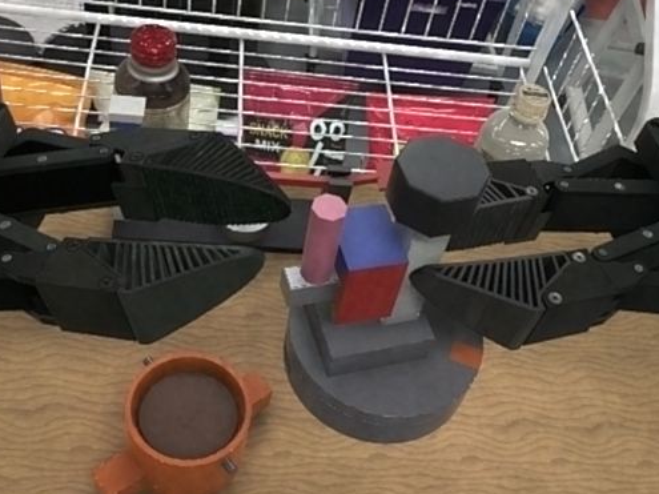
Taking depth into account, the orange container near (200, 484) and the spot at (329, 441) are four inches apart.
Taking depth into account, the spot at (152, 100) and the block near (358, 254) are seventeen inches apart.
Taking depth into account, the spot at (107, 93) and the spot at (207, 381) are twenty-two inches apart.
